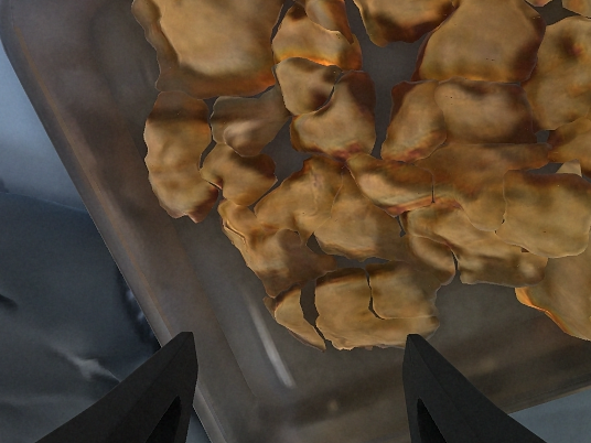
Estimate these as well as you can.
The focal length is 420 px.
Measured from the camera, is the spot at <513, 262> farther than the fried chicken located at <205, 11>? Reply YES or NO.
YES
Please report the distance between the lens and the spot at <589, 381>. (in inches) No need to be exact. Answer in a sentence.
It's about 7 in away.
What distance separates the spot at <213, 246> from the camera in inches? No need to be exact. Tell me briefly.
8 in, roughly.
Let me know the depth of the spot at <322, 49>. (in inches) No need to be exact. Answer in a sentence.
I'd say 6 in.
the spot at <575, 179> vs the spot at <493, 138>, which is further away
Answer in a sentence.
The spot at <493, 138> is more distant.
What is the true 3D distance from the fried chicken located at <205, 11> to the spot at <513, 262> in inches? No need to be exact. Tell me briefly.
Straight line: 6 in.
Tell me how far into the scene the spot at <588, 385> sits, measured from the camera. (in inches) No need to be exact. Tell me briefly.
Depth: 7 in.
